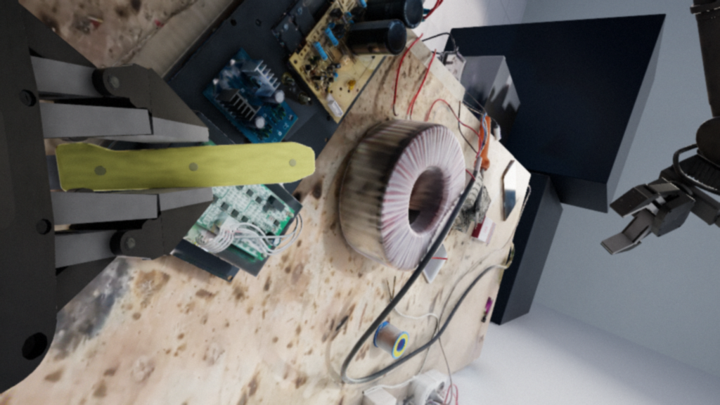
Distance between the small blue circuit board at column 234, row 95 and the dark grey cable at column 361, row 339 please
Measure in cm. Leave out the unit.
36
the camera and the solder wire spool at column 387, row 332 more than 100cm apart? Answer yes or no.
No.
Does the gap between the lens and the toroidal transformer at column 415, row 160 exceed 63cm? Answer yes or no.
No.
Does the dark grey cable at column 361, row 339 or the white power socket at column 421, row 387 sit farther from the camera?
white power socket
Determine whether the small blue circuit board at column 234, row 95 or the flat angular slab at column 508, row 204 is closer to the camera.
small blue circuit board
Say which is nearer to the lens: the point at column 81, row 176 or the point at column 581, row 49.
point at column 81, row 176
